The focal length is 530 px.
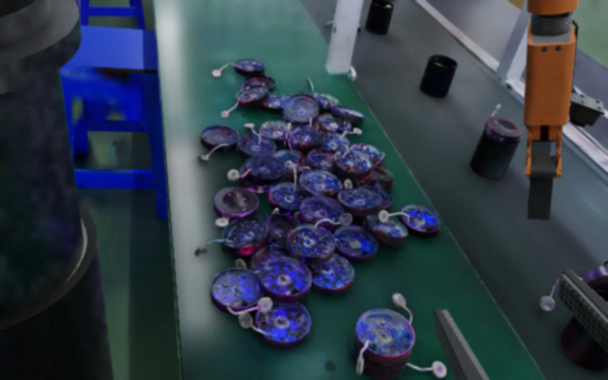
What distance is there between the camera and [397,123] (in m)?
1.00

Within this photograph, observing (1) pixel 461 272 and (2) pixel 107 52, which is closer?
(1) pixel 461 272

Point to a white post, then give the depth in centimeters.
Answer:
(342, 54), 108.5 centimeters

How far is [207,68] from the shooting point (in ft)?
3.40

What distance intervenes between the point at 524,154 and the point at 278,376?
68.1 centimetres

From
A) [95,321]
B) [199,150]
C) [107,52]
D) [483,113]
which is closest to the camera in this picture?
[95,321]

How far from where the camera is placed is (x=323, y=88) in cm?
104.7

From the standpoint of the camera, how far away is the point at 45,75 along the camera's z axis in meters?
0.26

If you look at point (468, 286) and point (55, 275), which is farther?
point (468, 286)

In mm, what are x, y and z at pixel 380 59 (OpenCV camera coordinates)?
(180, -307, 1233)

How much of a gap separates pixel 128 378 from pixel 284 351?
966mm

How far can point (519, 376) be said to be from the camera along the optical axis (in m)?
0.57

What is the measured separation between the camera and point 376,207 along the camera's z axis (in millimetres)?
712

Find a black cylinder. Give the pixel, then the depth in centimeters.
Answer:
[494, 158], 86.9 centimeters

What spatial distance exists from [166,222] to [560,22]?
1550 millimetres

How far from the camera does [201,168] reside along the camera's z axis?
30.67 inches

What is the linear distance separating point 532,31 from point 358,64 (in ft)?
2.33

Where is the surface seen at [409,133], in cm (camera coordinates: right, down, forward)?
(19.7, -10.5, 97.7)

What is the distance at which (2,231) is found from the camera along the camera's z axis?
298mm
